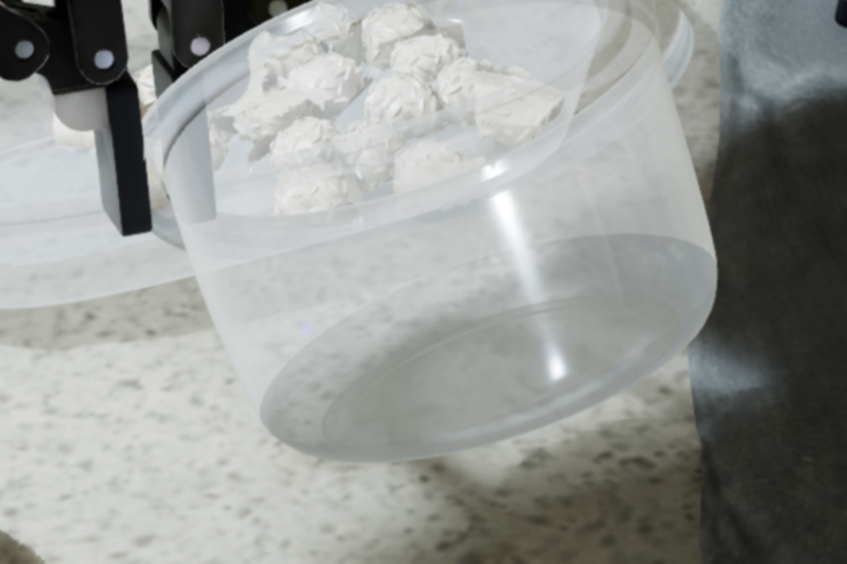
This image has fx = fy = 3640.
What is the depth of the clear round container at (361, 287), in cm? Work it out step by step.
Actual size: about 11.6 cm
Opposite edges: (193, 270), (687, 146)
Apparent size = sqrt((687 - 193)^2 + (270 - 146)^2) = 509 px
Depth = focal length * actual size / apparent size = 3640 * 11.6 / 509 = 83.0 cm
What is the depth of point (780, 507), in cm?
92.6
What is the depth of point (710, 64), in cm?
113.1
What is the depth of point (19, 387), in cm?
101.6
